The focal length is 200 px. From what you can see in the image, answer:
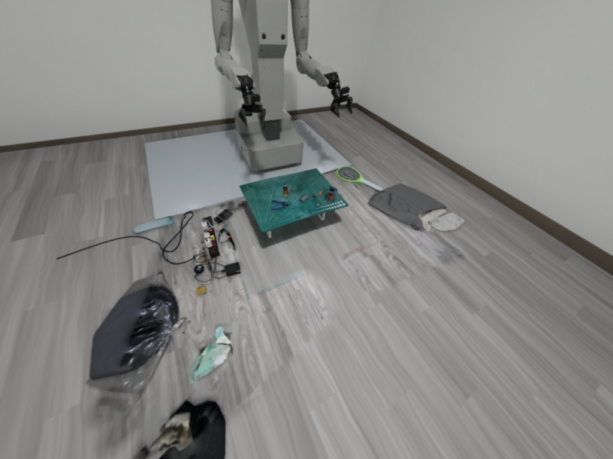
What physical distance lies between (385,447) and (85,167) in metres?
2.752

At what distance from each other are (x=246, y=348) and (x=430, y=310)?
3.456ft

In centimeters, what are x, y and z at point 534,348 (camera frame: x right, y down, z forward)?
(126.4, 65.9, 112.4)

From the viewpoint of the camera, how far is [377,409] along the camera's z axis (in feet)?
2.942

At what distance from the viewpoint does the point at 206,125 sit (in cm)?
232.9

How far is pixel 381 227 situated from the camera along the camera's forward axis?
1.591 m

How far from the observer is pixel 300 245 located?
1.412m

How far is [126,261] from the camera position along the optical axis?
1.219 metres

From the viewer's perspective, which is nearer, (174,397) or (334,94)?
(174,397)

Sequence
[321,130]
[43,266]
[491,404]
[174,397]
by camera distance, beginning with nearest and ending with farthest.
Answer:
[174,397] < [491,404] < [43,266] < [321,130]

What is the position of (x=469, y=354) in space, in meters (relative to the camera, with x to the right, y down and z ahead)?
(0.865, 0.661, 1.074)

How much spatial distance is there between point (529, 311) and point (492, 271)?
11.23 inches

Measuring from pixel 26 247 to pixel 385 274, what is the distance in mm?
2208

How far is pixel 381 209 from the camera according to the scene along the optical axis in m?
1.691

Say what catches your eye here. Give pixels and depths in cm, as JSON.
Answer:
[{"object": "fly swatter racket", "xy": [348, 174], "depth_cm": 197.9}, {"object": "green cutting mat", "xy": [255, 193], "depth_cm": 133.0}, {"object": "plastic bag", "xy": [212, 354], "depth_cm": 93.6}, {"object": "grey cushion", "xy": [397, 204], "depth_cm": 170.5}, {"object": "white bag", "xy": [448, 220], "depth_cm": 168.9}]

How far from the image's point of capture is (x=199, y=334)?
101.2 cm

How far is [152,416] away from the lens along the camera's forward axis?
81.7 centimetres

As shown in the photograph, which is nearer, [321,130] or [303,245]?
[303,245]
